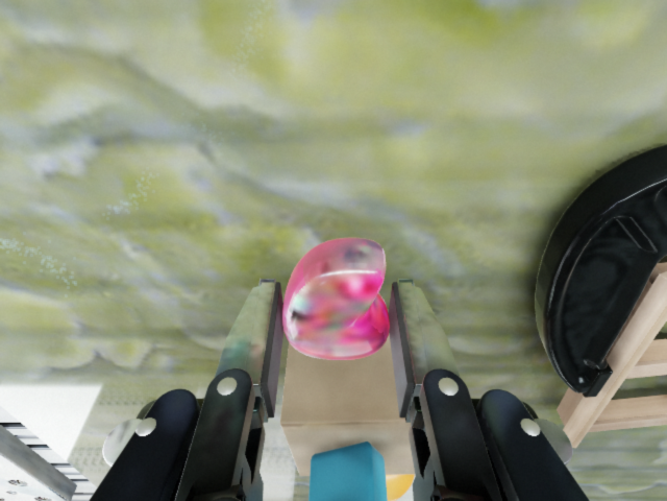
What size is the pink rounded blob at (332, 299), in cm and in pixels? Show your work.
Physical size ≈ 3.1 cm
Endpoints: (284, 299), (383, 299)
Size in pixels = 383 - 284 = 99 px
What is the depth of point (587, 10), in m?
0.119
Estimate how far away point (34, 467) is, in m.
0.347
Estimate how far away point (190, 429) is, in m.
0.087
